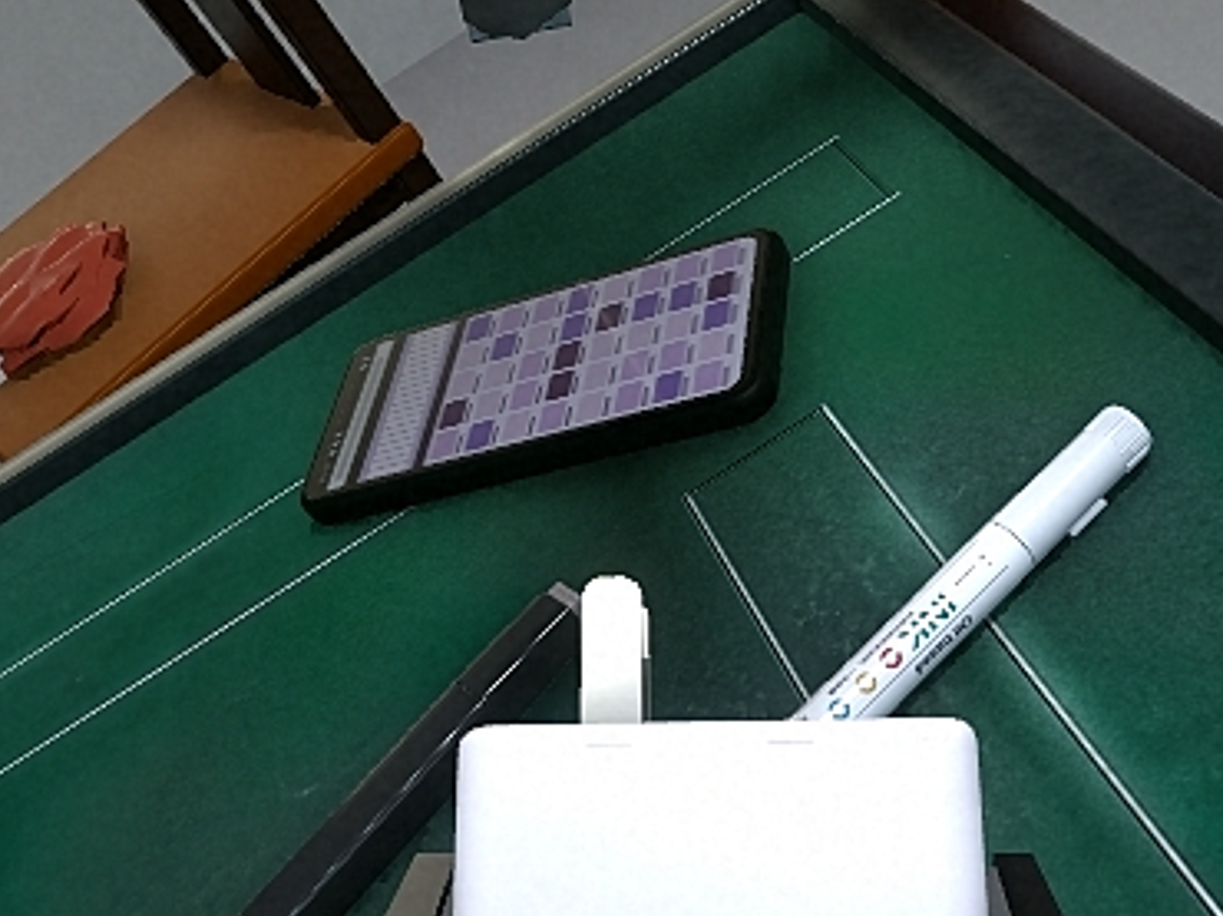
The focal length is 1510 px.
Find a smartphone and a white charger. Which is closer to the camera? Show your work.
Smartphone: at (632, 348), depth ≈ 45.8 cm
White charger: at (861, 844), depth ≈ 13.8 cm
Compare the depths: 13.8 < 45.8
Closer to the camera: white charger
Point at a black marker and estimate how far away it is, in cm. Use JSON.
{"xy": [295, 891], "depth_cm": 36.4}
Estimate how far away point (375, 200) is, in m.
1.267
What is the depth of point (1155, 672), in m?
0.324
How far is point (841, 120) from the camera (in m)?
0.517
